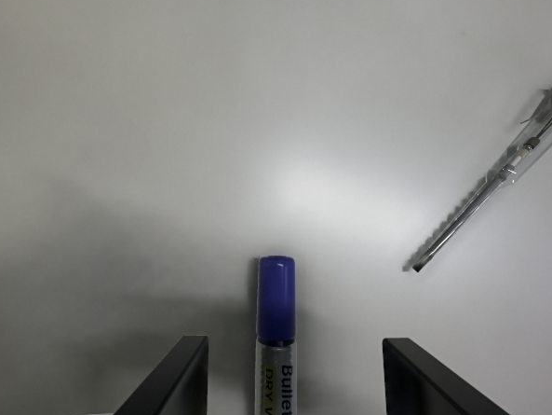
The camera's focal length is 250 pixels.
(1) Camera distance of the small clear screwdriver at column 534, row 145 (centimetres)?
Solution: Somewhere near 12.5 centimetres.
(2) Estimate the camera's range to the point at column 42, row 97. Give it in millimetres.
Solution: The camera is 139 millimetres from the point at column 42, row 97.
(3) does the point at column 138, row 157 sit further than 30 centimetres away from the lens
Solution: No.
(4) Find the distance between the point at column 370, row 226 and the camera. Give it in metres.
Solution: 0.133 metres from the camera.
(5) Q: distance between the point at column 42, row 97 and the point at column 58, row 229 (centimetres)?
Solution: Somewhere around 7.7 centimetres.
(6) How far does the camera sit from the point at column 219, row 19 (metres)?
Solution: The camera is 0.147 metres from the point at column 219, row 19.
